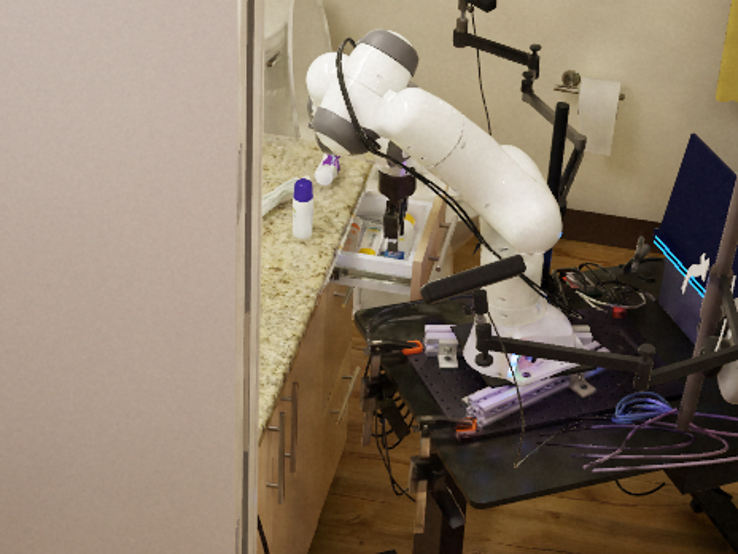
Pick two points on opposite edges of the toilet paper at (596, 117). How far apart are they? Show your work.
Real size ≈ 19.8 cm
Edge pixels: (591, 152), (602, 78)
Apparent size = √((602 - 591)² + (152 - 78)²) = 75 px
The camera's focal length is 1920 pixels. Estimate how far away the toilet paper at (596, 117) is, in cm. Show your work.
Distance = focal length · real size / apparent size = 1920 · 19.8 / 75 = 506.9 cm
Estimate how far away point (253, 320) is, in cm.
268.3
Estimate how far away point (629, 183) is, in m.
5.18
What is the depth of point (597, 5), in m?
4.90
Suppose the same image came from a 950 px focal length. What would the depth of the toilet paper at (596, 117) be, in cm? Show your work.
Distance = focal length · real size / apparent size = 950 · 19.8 / 75 = 250.8 cm
